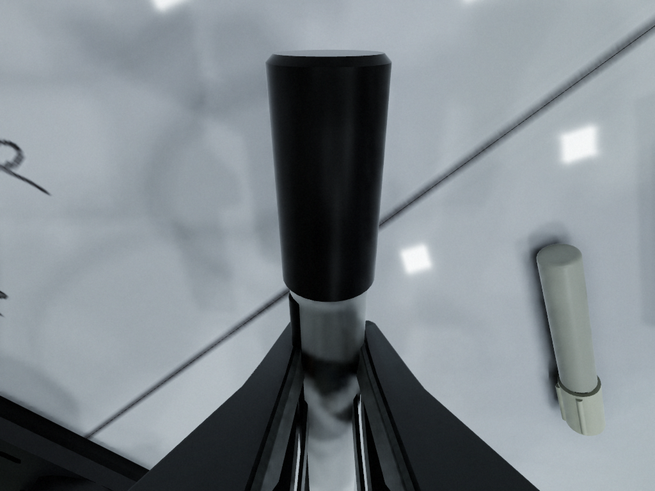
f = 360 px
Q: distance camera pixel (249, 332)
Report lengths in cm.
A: Looks like 19.4 cm.
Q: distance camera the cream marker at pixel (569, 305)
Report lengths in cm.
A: Looks like 16.1 cm.
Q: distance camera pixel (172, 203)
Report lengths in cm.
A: Looks like 15.7 cm.
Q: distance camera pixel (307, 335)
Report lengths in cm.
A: Looks like 7.7 cm.
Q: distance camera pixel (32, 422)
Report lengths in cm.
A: Looks like 22.8 cm.
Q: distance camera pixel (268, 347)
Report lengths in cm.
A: Looks like 20.0 cm.
